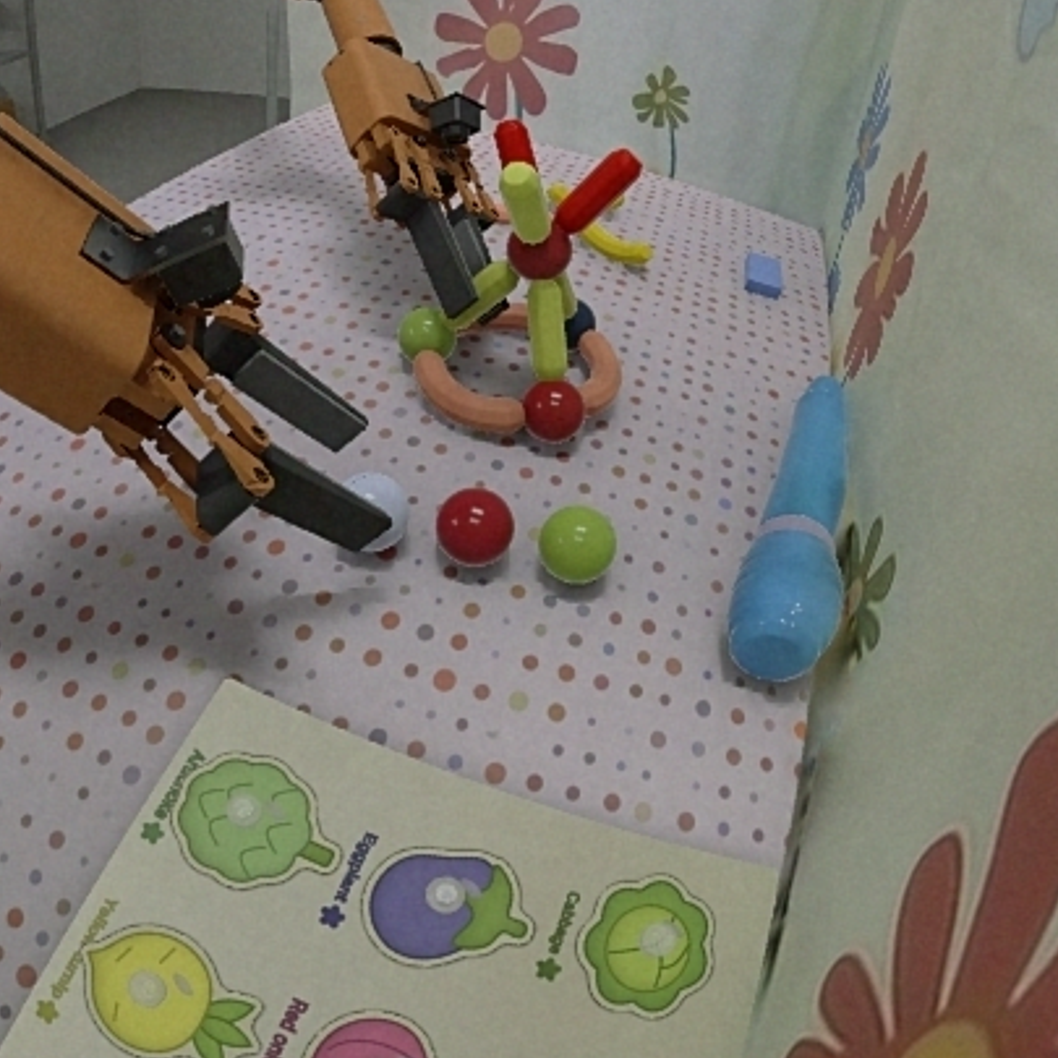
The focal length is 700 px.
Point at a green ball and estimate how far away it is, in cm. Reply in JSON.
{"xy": [589, 549], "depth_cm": 28.8}
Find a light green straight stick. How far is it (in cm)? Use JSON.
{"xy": [526, 205], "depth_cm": 29.4}
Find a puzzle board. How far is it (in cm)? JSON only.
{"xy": [403, 805], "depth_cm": 22.1}
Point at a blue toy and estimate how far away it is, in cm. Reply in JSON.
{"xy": [766, 609], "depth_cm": 26.4}
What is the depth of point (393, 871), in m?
0.203
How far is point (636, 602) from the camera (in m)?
0.308
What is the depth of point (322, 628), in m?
0.276
